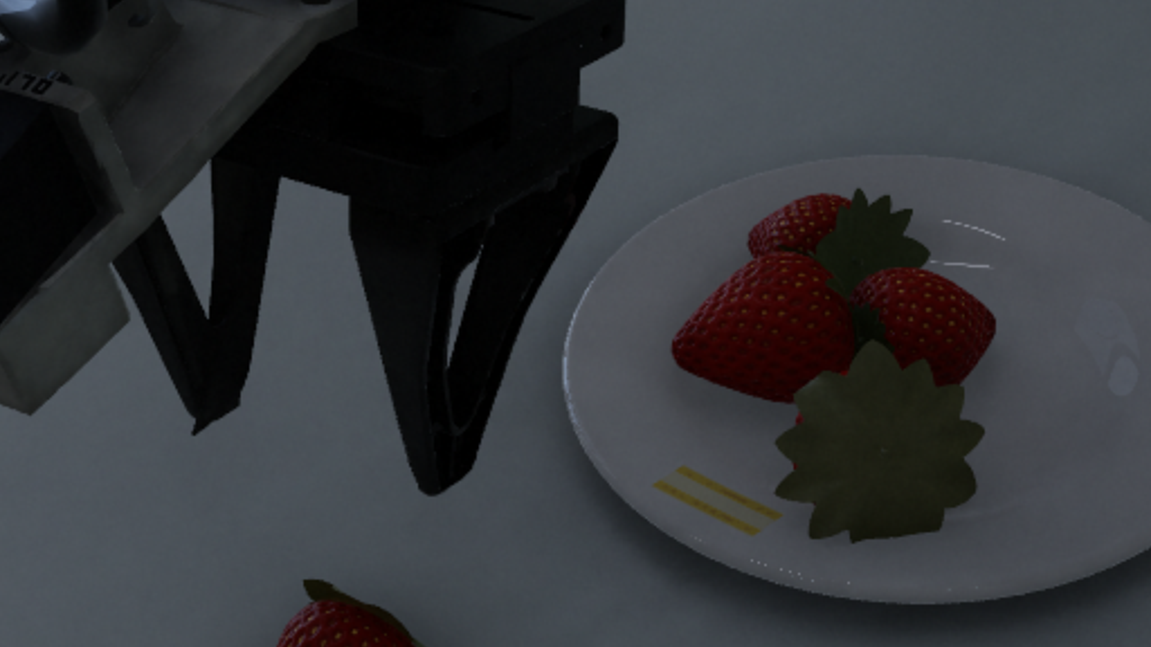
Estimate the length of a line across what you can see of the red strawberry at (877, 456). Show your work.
True size ≈ 4.1 cm
Endpoints: (869, 539), (889, 350)
Size in the image = √((889 - 869)² + (539 - 350)²) = 190 px
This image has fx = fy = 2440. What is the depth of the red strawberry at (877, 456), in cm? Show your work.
Depth = focal length · true size / size in the image = 2440 · 4.1 / 190 = 52.7 cm
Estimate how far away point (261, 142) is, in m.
0.436
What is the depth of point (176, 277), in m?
0.486
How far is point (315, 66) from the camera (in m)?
0.424
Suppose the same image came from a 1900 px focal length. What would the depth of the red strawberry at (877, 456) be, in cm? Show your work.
Depth = focal length · true size / size in the image = 1900 · 4.1 / 190 = 41.0 cm
